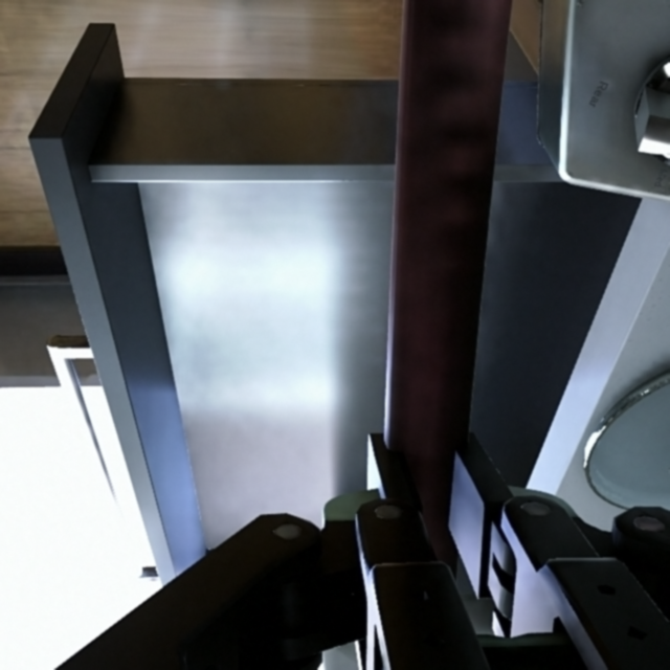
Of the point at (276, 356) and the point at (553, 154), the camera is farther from the point at (276, 356).
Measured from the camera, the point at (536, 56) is 414 mm away.
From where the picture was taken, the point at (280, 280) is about 589 mm away.
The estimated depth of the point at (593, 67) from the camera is 290 mm.
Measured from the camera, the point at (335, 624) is 119 mm away.
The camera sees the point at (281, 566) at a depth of 110 mm.
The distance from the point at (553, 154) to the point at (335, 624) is 273 mm.
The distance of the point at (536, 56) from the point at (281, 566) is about 389 mm.
